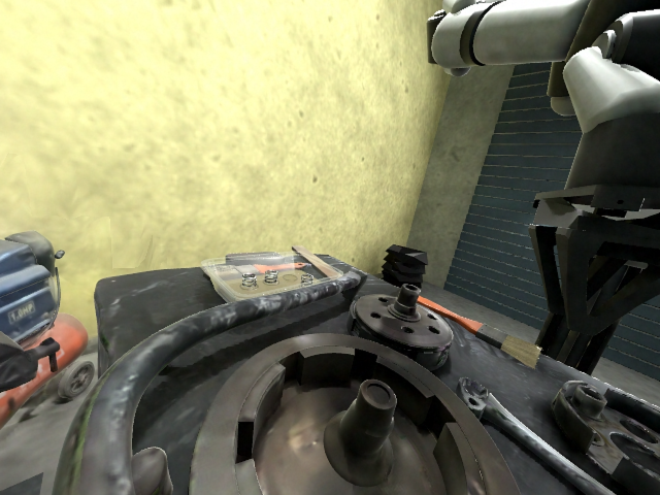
Checking: how far is the spot at (495, 10) from my camera right now, in cm? No need to be exact.
28
Checking: how far is the small silver lever near (498, 414) from my camera right now, in cm? No need to be exact.
19
Checking: how far is the orange handled paint brush near (502, 342) from my camera right now, in cm? No need to be exact.
29
Checking: how far is the silver clutch plate near (632, 415) from my camera right now, in cm? No need to be exact.
22
Checking: how far is the spot at (625, 465) from my camera right now, in cm? No need to be exact.
16
Checking: how far is the spot at (619, 96) from my camera right now, in cm? No need to be exact.
15
